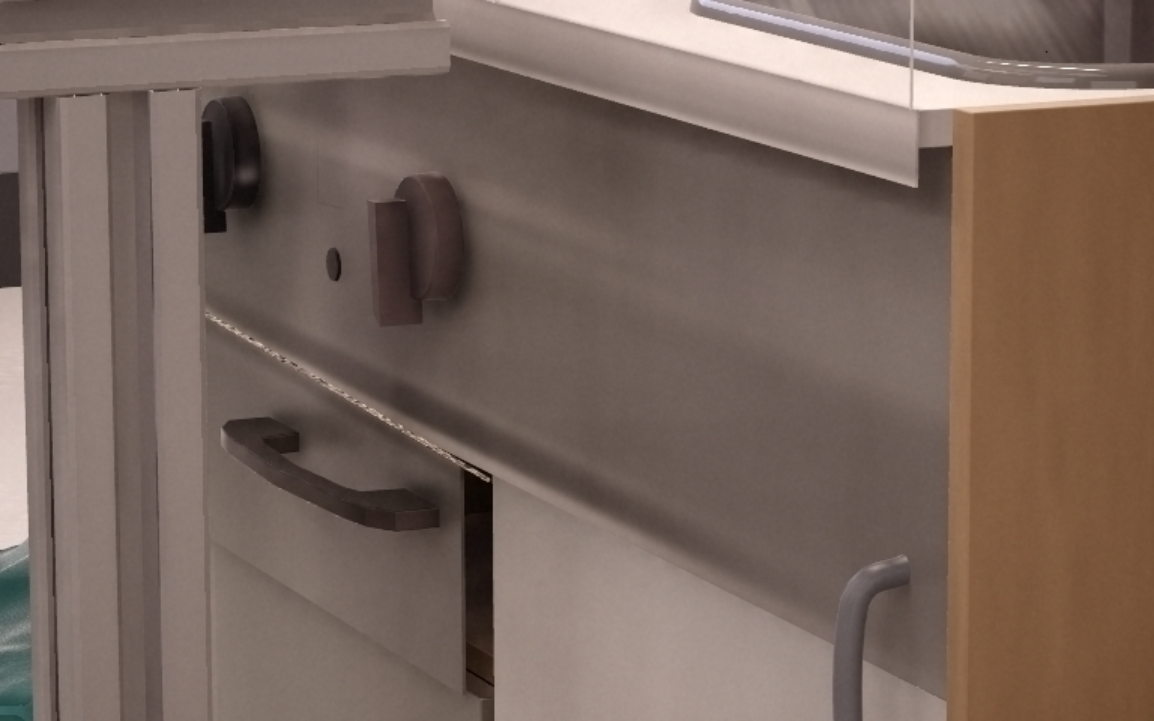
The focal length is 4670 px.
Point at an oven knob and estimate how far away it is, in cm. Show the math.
Pixel: (400, 271)
Opposite edges: (412, 174), (421, 322)
Span in pixels = √((421 − 412)² + (322 − 174)²) = 148 px
True span ≈ 5.0 cm
Distance = focal length × true span / span in pixels = 4670 × 5.0 / 148 = 157.8 cm
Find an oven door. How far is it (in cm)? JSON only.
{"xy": [283, 451], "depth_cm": 165.4}
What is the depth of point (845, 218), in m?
1.25
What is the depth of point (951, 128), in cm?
118.4
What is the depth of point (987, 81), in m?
1.23
